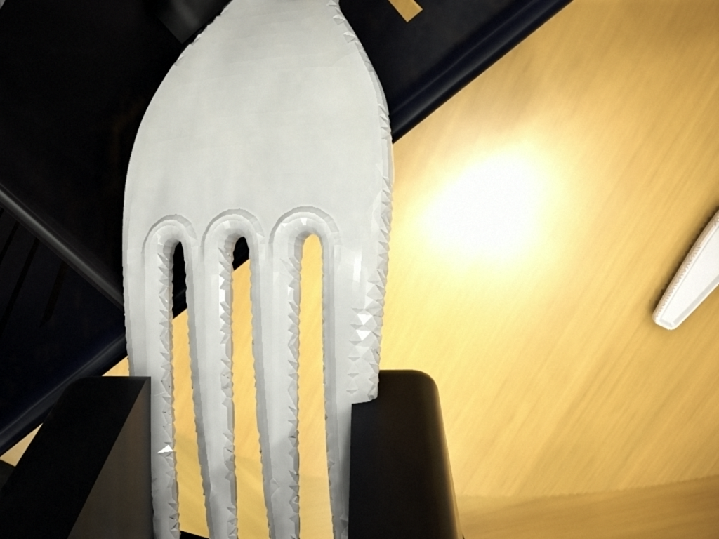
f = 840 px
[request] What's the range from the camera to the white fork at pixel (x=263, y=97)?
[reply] about 6.9 cm
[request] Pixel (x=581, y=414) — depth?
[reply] about 23.1 cm
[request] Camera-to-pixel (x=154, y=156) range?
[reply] about 7.2 cm
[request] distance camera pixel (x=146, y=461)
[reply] about 6.8 cm
